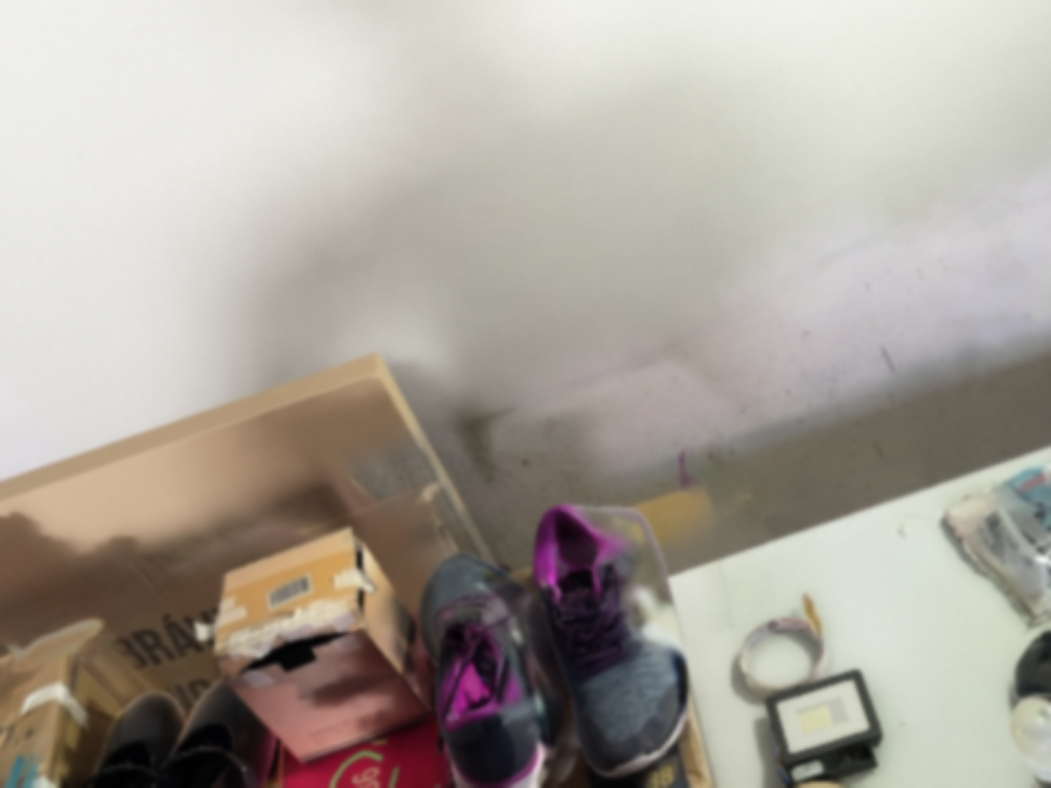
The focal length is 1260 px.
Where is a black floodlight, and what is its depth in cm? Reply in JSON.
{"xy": [826, 727], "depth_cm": 108.6}
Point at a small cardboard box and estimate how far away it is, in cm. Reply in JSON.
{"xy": [327, 684], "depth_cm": 104.0}
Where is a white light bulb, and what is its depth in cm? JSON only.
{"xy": [1038, 729], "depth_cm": 93.4}
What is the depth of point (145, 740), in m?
1.112
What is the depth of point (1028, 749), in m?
0.941
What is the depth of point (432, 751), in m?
1.073
